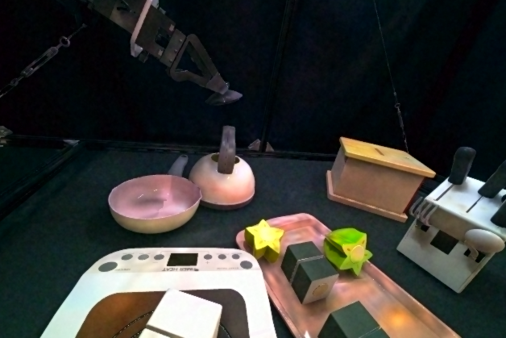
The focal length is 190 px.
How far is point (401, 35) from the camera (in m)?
0.56
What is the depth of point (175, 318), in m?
0.11
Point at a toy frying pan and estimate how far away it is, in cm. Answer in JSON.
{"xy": [172, 191], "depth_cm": 32.9}
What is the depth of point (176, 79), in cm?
22.9
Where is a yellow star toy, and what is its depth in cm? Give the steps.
Pixel: (270, 239)
Edge pixels: (244, 235), (280, 244)
Size in the image = sqrt((280 - 244)^2 + (244 - 235)^2) = 37 px
Actual size ≈ 4.6 cm
Distance from the camera = focal length * actual size / size in the image = 190 * 4.6 / 37 = 23.6 cm
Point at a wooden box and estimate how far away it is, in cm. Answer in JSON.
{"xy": [351, 172], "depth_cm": 38.6}
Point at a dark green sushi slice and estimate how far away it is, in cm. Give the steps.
Pixel: (321, 281)
Edge pixels: (291, 287), (337, 271)
Size in the image = sqrt((337 - 291)^2 + (287 - 271)^2) = 49 px
Actual size ≈ 5.2 cm
Distance from the camera = focal length * actual size / size in the image = 190 * 5.2 / 49 = 20.2 cm
